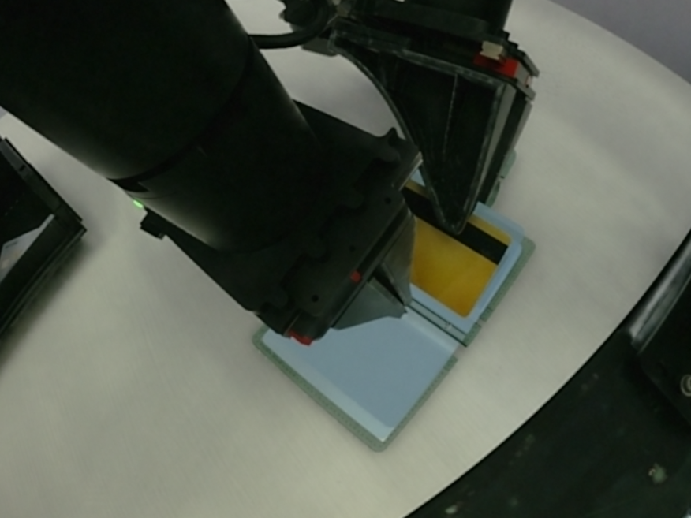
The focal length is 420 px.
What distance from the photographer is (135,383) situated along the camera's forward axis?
0.245 meters

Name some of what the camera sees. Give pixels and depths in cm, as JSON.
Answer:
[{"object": "silver card", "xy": [15, 249], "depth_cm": 31.5}]

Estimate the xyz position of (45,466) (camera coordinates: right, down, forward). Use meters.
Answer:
(-0.211, 0.151, 0.217)

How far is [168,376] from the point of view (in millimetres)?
246

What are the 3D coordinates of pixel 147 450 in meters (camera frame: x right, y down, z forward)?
(-0.122, 0.121, 0.222)

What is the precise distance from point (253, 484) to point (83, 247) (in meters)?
0.244

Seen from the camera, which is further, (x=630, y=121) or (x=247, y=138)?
(x=630, y=121)

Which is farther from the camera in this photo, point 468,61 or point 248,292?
point 468,61

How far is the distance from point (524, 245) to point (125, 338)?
28.0 cm

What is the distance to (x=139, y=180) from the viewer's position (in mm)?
91

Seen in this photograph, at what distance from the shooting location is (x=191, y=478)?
0.212m

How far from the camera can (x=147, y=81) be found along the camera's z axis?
0.069 m

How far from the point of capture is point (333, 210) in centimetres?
13.5

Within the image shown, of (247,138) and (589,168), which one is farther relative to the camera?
(589,168)

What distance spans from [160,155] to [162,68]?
0.84 inches

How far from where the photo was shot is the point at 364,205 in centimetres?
13.5

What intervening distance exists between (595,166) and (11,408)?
503 mm

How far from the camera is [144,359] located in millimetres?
253
